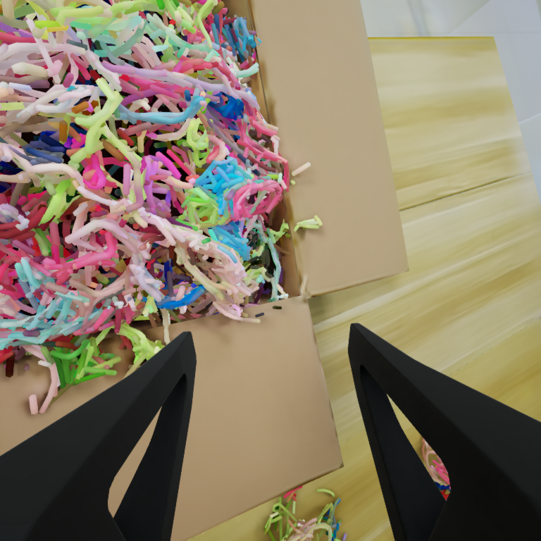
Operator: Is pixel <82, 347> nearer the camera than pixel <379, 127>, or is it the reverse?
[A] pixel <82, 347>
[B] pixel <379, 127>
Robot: [A] pixel <82, 347>
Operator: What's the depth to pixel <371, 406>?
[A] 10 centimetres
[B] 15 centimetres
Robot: [A] 10 centimetres
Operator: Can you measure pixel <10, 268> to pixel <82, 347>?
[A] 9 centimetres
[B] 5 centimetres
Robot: [A] 9 centimetres
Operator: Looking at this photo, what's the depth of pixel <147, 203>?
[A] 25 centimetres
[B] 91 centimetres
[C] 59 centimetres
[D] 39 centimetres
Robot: [A] 25 centimetres
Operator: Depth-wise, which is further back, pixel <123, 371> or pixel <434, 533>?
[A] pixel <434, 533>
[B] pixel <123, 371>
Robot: [B] pixel <123, 371>
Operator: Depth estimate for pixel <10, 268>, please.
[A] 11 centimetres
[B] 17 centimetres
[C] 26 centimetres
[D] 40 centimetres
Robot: [C] 26 centimetres
